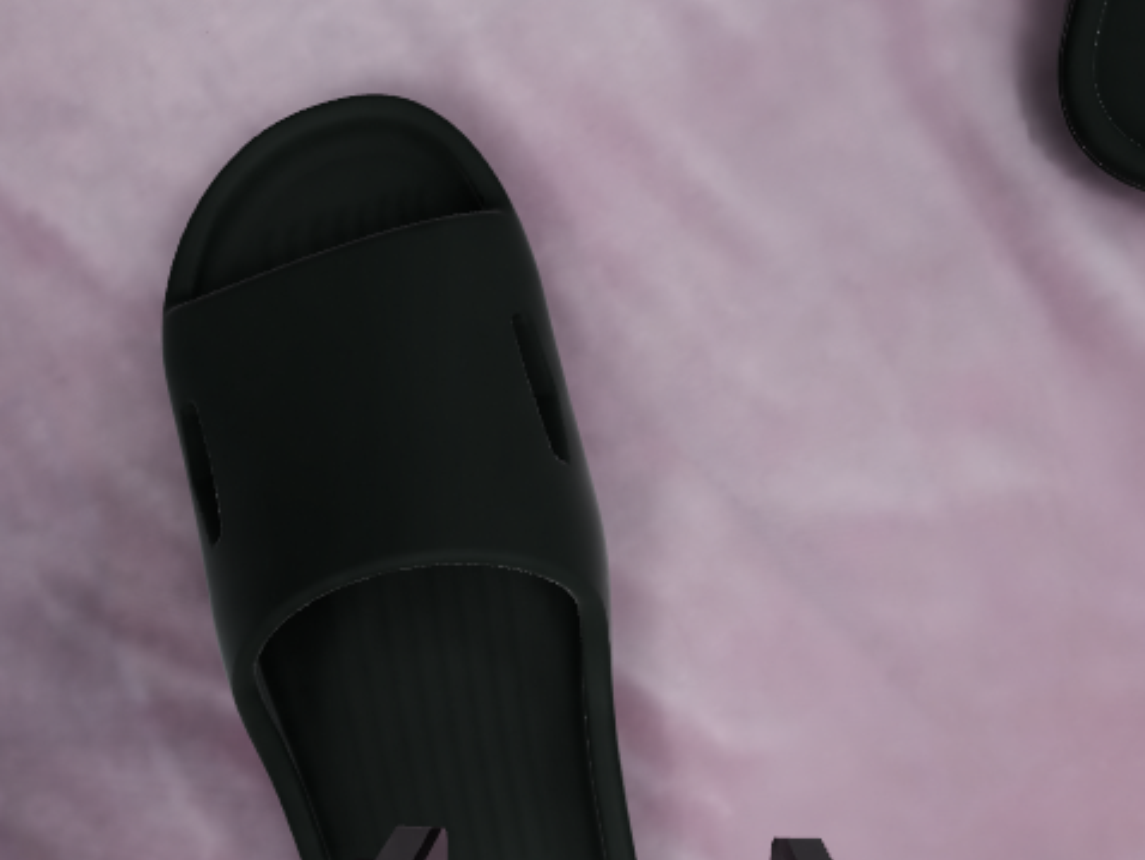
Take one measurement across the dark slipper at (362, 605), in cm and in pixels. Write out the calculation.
Actual size ≈ 9.8 cm
Opposite edges: (215, 635), (607, 557)
Size in the image = √((607 − 215)² + (635 − 557)²) = 400 px
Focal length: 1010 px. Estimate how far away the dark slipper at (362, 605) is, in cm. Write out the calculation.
Distance = focal length × actual size ÷ size in the image = 1010 × 9.8 ÷ 400 = 24.7 cm
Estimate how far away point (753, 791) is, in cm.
29.7
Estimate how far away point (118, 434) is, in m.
0.297
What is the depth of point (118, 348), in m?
0.297
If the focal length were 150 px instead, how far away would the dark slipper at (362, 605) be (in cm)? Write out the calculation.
Distance = focal length × actual size ÷ size in the image = 150 × 9.8 ÷ 400 = 3.7 cm
